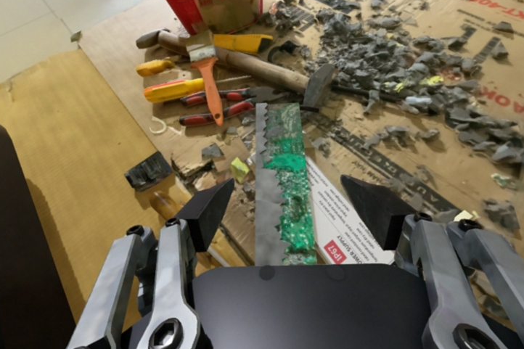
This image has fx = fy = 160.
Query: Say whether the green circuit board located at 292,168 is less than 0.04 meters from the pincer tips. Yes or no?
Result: No.
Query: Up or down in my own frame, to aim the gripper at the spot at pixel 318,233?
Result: Down.
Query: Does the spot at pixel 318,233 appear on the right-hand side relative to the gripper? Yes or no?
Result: Yes.
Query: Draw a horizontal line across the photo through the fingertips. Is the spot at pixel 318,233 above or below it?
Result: Below.
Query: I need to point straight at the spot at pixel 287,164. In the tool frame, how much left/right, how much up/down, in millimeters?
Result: Right: 4 millimeters and down: 13 millimeters.
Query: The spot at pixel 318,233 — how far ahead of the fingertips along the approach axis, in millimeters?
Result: 17 millimeters.
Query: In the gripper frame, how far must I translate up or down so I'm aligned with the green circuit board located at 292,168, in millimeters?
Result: Down: 17 millimeters.
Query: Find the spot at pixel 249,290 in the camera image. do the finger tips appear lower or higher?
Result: Higher.
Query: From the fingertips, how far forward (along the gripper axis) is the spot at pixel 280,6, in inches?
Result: 14 inches.
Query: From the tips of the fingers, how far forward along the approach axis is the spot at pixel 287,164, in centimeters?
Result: 6 centimeters.
